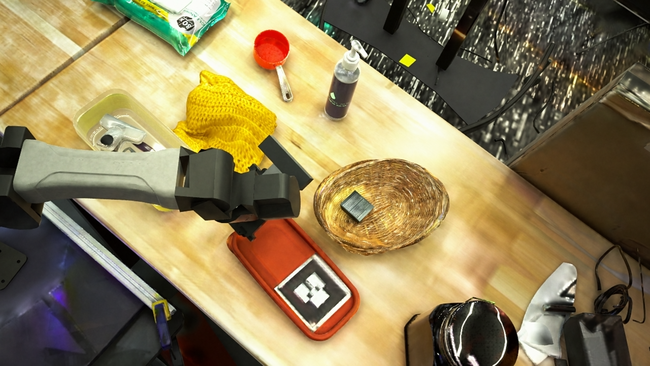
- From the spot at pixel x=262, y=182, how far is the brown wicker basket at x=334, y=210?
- I'd say 27.0 centimeters.
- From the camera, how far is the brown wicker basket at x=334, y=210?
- Somewhere near 90.4 centimeters.
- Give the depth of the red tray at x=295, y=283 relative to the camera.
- About 85.7 centimeters from the camera.
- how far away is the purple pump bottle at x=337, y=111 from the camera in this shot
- Around 98.7 centimeters.
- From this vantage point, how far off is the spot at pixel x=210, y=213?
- The spot at pixel x=210, y=213 sits about 63.1 centimeters away.
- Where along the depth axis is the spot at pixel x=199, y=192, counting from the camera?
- Maybe 60.4 centimeters.
